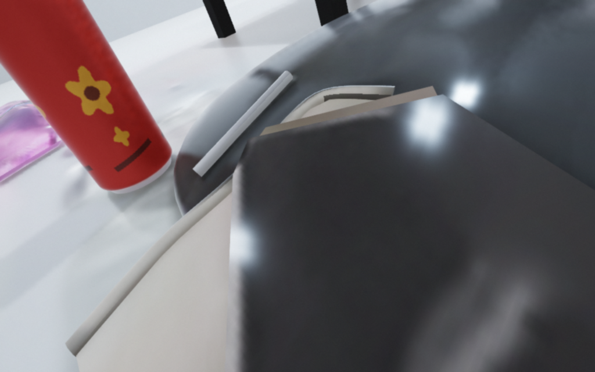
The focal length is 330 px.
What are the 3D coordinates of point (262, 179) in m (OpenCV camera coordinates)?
(-0.010, -0.002, 0.096)

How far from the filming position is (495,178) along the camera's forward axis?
0.246ft

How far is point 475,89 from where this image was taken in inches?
5.09

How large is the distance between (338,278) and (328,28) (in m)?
0.234

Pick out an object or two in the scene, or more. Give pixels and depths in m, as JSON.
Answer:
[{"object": "light grey rod", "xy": [230, 136], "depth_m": 0.186}, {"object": "red can", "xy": [108, 106], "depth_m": 0.206}]

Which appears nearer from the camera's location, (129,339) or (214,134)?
(129,339)

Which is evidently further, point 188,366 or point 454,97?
point 454,97

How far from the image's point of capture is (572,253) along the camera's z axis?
6.0 cm

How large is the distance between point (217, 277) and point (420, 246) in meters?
0.065

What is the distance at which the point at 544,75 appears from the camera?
0.122 meters

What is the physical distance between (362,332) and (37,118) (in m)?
0.465

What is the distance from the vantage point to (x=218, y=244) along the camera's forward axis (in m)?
0.114

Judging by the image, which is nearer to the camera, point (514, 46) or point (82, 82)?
point (514, 46)

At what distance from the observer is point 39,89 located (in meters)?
0.190

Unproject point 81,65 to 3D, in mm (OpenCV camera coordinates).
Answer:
(-124, -69, 192)

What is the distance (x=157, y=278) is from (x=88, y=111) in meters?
0.141

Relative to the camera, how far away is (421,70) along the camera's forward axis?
14.9 centimetres

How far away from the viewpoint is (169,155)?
9.81 inches
